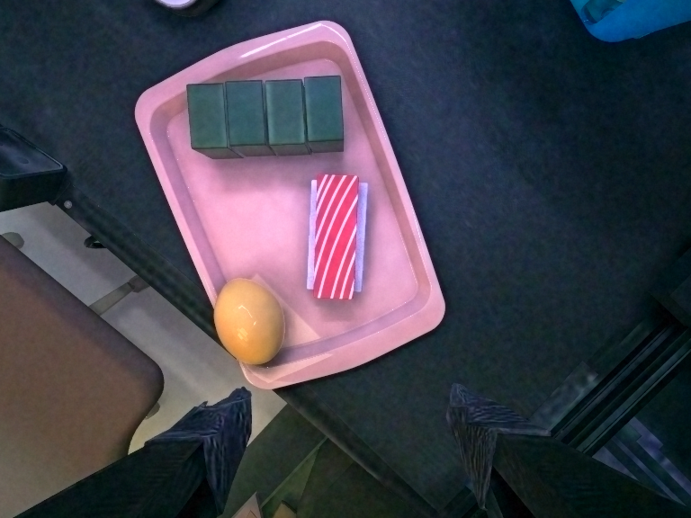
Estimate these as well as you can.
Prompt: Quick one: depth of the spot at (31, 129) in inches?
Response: 9.7 inches.

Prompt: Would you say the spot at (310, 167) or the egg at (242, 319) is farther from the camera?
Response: The spot at (310, 167).

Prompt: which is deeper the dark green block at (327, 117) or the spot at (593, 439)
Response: The spot at (593, 439).

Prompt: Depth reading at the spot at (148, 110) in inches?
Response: 9.2 inches.

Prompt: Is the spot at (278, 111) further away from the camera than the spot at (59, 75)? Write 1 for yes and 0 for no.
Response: 0

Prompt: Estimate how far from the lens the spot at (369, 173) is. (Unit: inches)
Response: 9.8 inches.

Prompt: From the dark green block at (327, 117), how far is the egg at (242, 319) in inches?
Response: 5.1 inches.

